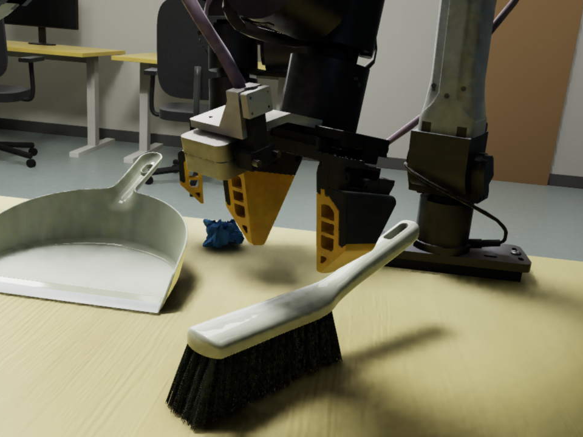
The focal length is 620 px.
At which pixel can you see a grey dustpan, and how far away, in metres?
(71, 261), 0.656 metres

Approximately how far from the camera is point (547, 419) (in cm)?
45.4

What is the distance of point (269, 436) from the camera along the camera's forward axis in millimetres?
408

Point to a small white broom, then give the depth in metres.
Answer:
[246,338], 0.423 metres

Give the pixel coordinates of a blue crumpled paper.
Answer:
[226, 233]

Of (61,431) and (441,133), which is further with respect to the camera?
(441,133)

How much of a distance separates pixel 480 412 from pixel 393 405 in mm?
64

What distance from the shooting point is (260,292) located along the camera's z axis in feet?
2.06

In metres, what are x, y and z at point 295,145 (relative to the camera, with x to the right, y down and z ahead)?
(0.003, -0.048, 0.416)

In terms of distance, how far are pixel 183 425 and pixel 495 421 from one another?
8.65 inches

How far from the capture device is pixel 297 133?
417mm

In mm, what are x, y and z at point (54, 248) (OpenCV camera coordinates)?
(-262, 33, 689)

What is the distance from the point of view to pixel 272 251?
29.35 inches

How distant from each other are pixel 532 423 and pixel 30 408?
0.35m

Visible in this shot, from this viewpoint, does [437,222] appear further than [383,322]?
Yes

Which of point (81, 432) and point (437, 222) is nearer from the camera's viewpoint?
point (81, 432)

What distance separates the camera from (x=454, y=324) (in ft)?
1.95

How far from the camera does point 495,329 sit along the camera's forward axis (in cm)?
58.9

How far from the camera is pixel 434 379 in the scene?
49.4 cm

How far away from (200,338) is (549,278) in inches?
19.01
